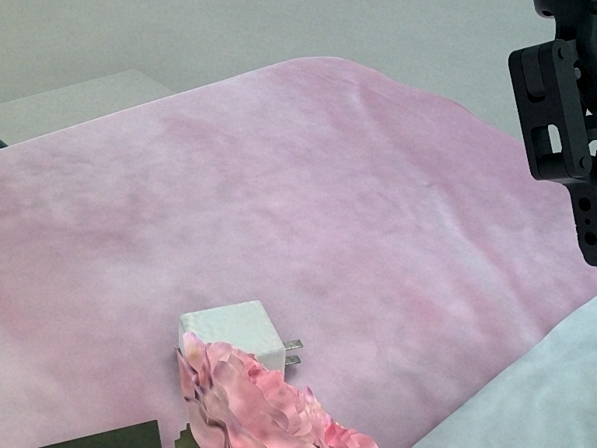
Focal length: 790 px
the spot at (516, 57) depth (from camera)	346 mm.
the spot at (507, 434) / the spot at (576, 387) distance	63 mm.
the spot at (569, 443) depth	445 mm.
camera proximity the spot at (560, 89) vs the spot at (576, 387)	The spot at (560, 89).
the spot at (507, 434) depth (from camera)	448 mm.
camera depth of the spot at (595, 15)	348 mm.
d(the spot at (560, 89), the spot at (595, 15))	43 mm.
